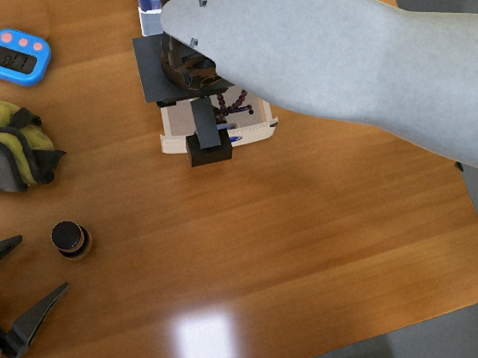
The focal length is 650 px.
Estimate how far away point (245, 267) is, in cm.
73.6
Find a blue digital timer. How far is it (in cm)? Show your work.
Location: (11, 51)
Endpoints: (9, 81), (25, 32)
Span in the image = sqrt((25 - 9)**2 + (81 - 32)**2) = 52 px
Physical span ~ 6.2 cm
Distance = focal length * physical span / span in the image = 650 * 6.2 / 52 = 77.5 cm
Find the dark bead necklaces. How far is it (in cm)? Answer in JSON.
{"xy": [225, 111], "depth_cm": 75.9}
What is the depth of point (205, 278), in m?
0.73
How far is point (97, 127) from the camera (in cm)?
76.0
